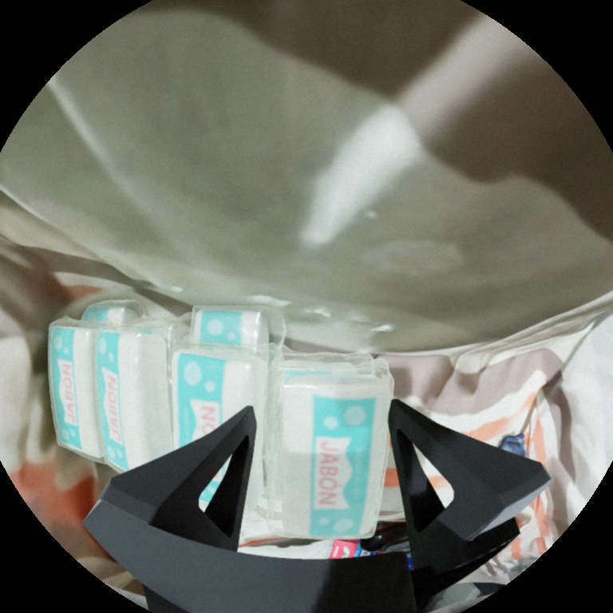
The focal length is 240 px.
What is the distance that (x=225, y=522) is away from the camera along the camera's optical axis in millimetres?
62

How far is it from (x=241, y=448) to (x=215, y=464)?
33mm

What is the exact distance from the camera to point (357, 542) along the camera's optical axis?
23.1 centimetres

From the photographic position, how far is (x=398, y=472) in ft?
0.262

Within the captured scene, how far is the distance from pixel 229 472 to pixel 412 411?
0.081 meters

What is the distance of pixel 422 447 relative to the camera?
0.209 ft

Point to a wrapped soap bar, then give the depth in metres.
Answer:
(334, 461), 0.100 metres

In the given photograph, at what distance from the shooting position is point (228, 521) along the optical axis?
0.205 ft

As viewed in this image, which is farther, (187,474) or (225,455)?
(225,455)

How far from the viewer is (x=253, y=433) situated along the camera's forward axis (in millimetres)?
100

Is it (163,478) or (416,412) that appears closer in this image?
(163,478)

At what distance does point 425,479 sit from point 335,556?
35.1cm

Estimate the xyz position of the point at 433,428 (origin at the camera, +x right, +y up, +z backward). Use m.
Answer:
(0.043, -0.041, -0.064)

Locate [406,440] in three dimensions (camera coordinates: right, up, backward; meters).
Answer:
(0.044, -0.059, -0.085)

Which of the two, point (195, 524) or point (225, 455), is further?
point (225, 455)

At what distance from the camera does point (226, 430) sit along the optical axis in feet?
0.246

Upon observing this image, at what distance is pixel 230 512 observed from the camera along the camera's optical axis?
66 mm

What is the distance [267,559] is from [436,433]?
2.39 inches
